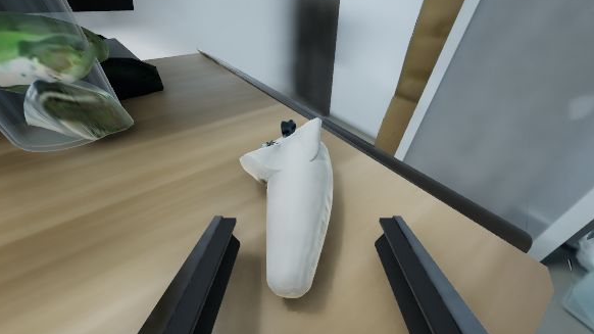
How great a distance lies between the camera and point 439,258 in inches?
5.46

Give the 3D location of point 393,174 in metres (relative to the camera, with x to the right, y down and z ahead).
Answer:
(0.087, 0.007, 0.202)

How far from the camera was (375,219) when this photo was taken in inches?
6.42

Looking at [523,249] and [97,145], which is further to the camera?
[97,145]

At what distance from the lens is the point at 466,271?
132 mm

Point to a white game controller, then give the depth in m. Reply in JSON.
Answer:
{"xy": [288, 172], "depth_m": 0.139}

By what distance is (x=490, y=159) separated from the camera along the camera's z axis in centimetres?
92.2

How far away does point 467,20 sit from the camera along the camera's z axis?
2.928 feet

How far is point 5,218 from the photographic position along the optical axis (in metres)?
0.167

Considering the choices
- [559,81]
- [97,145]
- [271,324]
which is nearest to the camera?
[271,324]

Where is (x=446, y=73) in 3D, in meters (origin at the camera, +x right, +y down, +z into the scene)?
(0.663, -0.415, 0.991)

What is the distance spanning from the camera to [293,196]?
0.127 meters

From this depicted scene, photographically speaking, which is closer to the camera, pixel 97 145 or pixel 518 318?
pixel 518 318

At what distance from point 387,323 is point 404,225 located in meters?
0.050

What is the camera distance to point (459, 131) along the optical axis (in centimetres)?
99.3

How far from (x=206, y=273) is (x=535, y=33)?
1171 mm

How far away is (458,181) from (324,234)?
3.868 feet

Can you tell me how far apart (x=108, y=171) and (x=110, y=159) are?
19 mm

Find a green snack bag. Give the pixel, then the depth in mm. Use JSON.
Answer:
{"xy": [69, 59], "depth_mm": 203}
